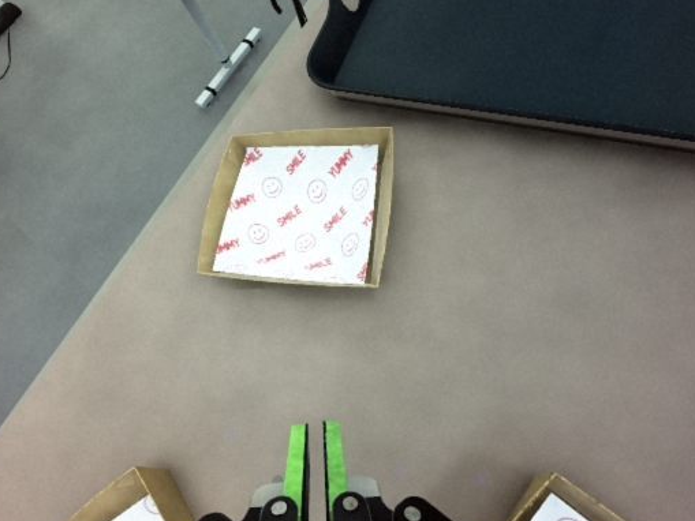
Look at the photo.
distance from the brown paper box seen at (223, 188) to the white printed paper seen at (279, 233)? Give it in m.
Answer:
They're about 0.062 m apart.
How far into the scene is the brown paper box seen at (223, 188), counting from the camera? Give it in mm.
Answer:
Roughly 260 mm from the viewpoint.
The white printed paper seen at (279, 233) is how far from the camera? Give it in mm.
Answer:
It's about 265 mm away.
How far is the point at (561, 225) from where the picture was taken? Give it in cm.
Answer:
About 22.9 cm.
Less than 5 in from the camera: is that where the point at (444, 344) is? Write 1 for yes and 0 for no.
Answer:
0
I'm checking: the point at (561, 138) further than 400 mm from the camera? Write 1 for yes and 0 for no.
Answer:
0
